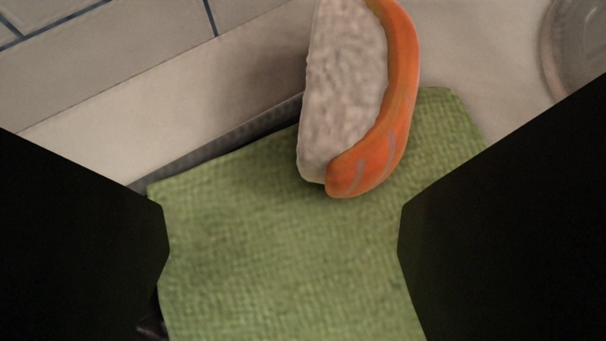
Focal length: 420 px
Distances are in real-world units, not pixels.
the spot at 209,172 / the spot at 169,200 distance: 1.4cm
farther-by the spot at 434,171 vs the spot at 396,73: 2.3cm
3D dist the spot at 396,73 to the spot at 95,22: 8.6cm
